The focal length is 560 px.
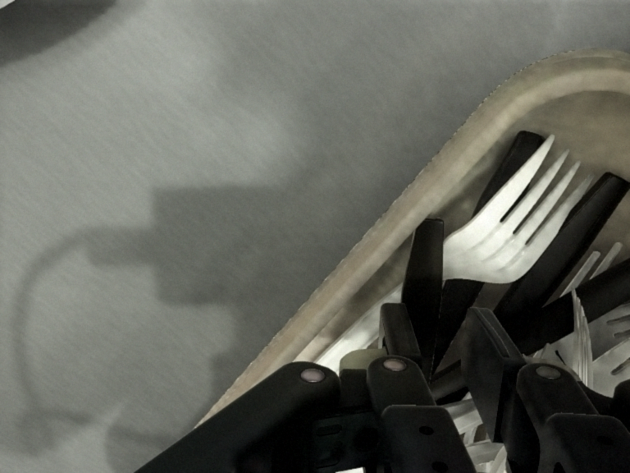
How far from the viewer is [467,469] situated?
0.280ft

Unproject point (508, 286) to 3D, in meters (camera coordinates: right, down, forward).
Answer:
(0.067, 0.017, 0.195)

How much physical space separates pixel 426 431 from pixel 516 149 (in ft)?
0.338

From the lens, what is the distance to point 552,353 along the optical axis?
0.186 m

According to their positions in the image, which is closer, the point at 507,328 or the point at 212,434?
the point at 212,434

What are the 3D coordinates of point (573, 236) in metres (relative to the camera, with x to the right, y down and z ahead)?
(0.079, 0.000, 0.173)

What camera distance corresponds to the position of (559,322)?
0.182 metres

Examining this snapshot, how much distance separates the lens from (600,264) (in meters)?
0.191

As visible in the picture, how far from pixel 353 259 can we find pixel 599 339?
0.346ft

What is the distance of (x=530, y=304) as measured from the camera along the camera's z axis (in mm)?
184

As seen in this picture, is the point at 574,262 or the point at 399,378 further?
the point at 574,262

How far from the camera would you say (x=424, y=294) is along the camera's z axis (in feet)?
0.585

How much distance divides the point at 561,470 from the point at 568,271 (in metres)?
0.091

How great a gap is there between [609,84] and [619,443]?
0.071 metres

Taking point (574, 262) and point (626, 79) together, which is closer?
point (626, 79)

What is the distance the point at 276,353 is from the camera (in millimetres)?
153

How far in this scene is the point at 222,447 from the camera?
0.095m
